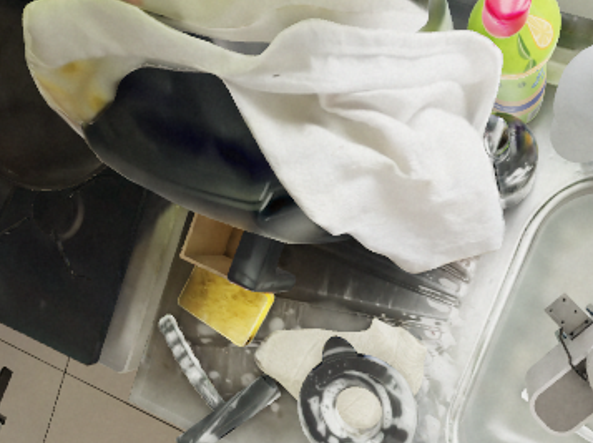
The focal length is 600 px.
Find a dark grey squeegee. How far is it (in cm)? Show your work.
Position in the image: (233, 415)
Endpoints: (159, 320), (236, 427)
Apparent size = sqrt((236 - 159)^2 + (427 - 320)^2) = 132 px
Actual size: about 16.0 cm
Depth = focal length * actual size / apparent size = 600 * 16.0 / 132 = 72.7 cm
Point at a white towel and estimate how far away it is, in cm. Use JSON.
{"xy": [347, 58], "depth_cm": 33.1}
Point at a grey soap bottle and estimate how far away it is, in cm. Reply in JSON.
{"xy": [587, 126], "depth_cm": 43.5}
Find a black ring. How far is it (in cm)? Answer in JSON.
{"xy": [334, 433], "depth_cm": 67.1}
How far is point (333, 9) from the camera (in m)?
0.330
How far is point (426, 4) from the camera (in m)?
0.343
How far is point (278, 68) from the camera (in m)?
0.335
